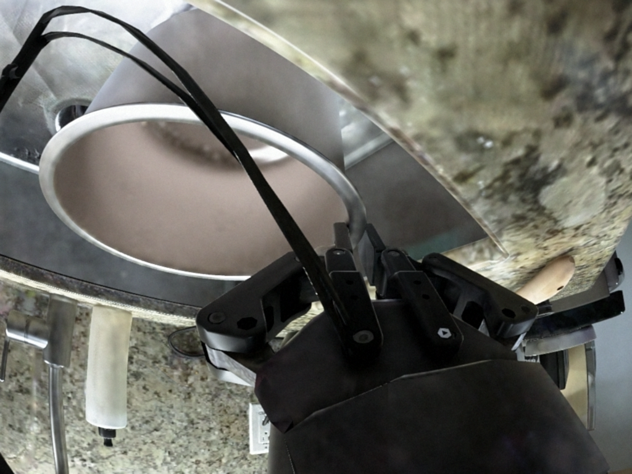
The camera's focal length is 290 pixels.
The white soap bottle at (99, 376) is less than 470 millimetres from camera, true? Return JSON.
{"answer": true}
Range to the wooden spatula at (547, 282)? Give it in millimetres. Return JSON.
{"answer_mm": 155}
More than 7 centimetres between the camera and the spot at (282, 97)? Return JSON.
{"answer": true}
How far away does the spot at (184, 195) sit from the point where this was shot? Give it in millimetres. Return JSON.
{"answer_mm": 256}
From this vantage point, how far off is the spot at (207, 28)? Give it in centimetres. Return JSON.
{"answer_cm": 11.1}
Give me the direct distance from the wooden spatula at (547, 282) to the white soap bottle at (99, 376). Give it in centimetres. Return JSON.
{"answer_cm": 49.1}
